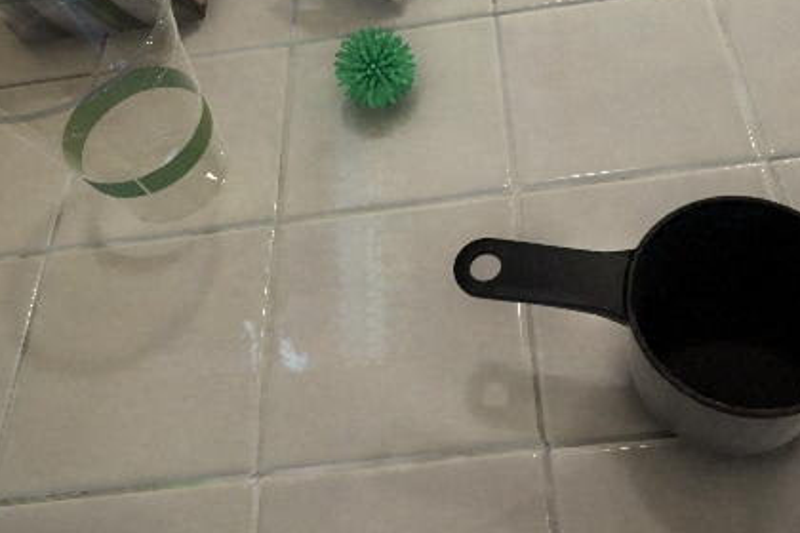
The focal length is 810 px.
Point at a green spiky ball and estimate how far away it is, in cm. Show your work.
Position in the image: (380, 80)
Endpoints: (374, 27), (374, 108)
Size in pixels = 108 - 27 = 81 px
Actual size ≈ 3.9 cm
Depth = focal length · actual size / size in pixels = 810 · 3.9 / 81 = 39.0 cm
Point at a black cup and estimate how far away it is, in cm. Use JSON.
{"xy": [762, 278], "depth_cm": 31.4}
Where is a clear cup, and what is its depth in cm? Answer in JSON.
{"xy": [94, 40], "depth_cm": 36.5}
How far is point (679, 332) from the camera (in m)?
0.318
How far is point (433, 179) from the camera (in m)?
0.376
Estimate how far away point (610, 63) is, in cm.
40.0
